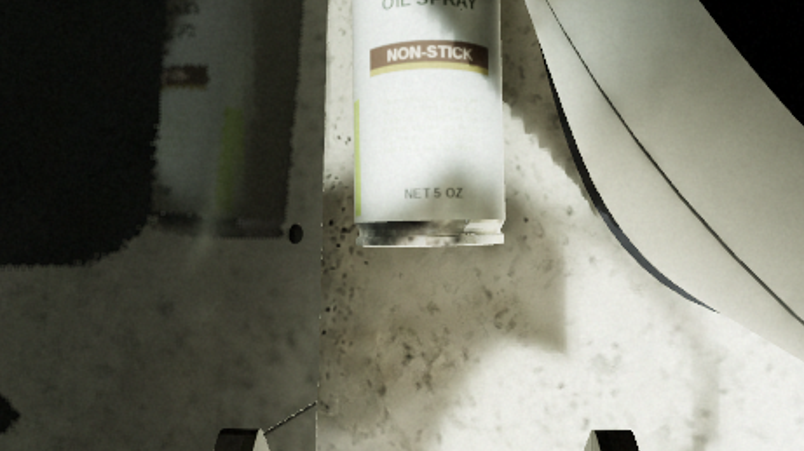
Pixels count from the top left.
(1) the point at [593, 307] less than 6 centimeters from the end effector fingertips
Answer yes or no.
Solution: no
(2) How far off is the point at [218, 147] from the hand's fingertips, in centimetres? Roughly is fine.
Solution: 10 centimeters
